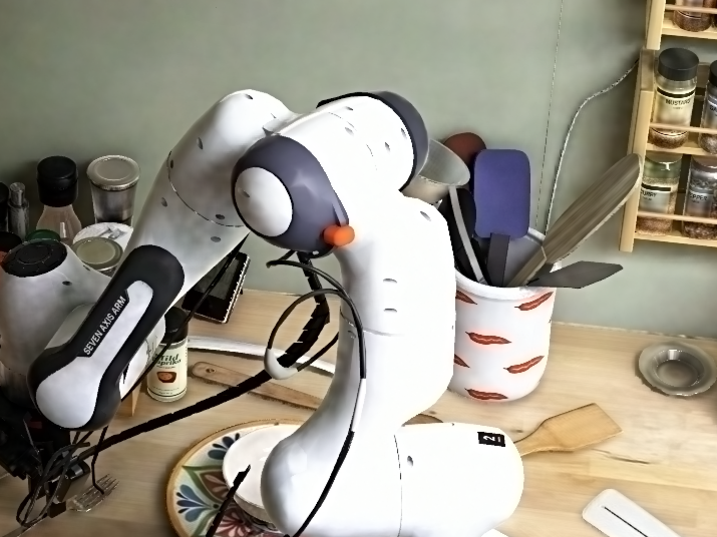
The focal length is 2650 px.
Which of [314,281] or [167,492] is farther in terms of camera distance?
[167,492]

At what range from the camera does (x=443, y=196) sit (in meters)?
3.048

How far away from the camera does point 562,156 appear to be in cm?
315.6

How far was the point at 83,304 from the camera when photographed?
2.737 metres

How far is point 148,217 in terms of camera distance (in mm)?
2579

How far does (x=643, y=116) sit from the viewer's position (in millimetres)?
2995

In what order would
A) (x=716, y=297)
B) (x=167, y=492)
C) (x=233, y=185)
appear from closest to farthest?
(x=233, y=185), (x=167, y=492), (x=716, y=297)

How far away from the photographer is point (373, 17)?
307.3 centimetres

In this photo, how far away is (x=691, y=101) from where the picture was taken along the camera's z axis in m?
3.011

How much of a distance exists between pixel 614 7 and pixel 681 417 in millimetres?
510

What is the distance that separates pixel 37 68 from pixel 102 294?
2.075 ft

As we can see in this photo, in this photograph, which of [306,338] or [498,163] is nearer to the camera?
[306,338]

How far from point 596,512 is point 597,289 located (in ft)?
1.159

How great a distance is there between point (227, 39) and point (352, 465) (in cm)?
76.6

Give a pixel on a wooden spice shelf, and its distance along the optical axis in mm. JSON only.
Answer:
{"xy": [644, 84], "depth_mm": 2984}

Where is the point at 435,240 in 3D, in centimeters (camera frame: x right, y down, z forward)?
(7.1, -2.5, 243.7)

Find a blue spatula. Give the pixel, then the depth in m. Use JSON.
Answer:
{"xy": [495, 216], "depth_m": 3.158}

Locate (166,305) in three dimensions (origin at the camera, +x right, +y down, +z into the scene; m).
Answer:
(-0.187, 0.036, 2.590)

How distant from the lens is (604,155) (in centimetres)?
315.7
